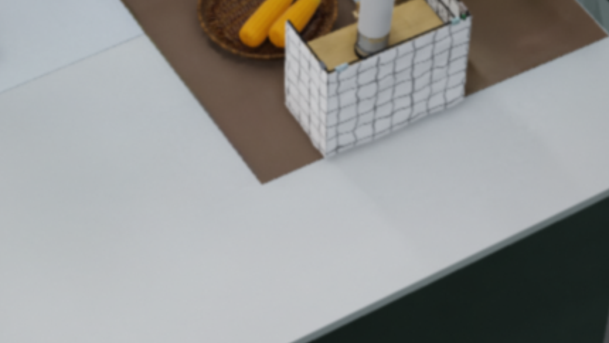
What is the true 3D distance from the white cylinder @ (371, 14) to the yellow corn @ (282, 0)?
1.3 feet.
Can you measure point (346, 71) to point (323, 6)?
1.5 feet.
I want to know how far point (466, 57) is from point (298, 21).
1.2 feet.
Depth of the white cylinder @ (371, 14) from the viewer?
12.1 feet.
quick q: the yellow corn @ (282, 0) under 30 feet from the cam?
Yes.
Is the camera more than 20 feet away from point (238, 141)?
No.
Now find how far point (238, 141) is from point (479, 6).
2.0 feet.
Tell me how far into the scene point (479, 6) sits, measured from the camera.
13.5 feet.
